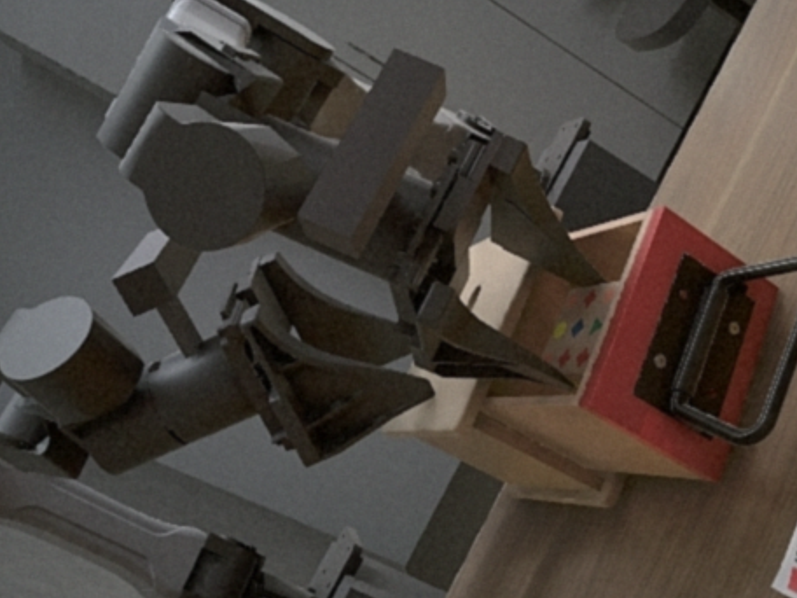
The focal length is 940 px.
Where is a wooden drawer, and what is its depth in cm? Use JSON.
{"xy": [663, 399], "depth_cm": 46.7}
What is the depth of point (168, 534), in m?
0.869
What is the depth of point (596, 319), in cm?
50.5
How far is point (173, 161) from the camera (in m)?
0.412
